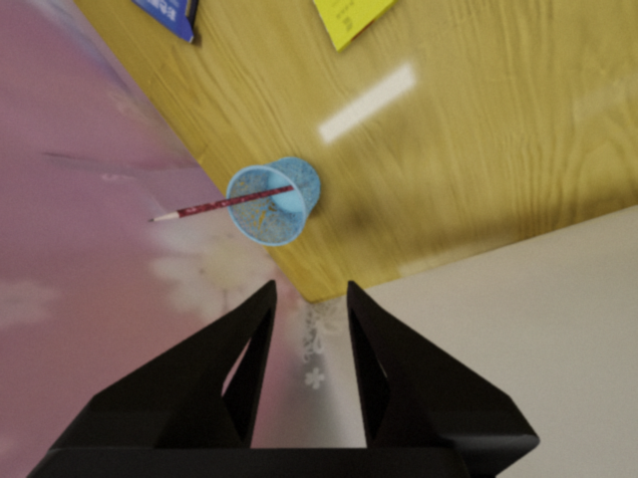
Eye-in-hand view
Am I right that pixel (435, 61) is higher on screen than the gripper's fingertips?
Yes.
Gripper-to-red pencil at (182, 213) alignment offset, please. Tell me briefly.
Roughly 4.7 inches left and 0.5 inches up.
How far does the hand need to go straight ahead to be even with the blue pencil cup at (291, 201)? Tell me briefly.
8.4 inches.
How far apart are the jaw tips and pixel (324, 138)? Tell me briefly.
The fingertips are 8.6 inches from pixel (324, 138).
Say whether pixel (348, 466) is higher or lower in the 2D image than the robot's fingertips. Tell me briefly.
Pixel (348, 466) is lower in the 2D image.
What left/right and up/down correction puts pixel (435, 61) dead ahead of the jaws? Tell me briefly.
Move the gripper 5.0 inches right and 5.6 inches up.
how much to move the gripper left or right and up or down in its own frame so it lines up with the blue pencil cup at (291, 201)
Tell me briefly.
Shift 1.4 inches left and 0.7 inches down.
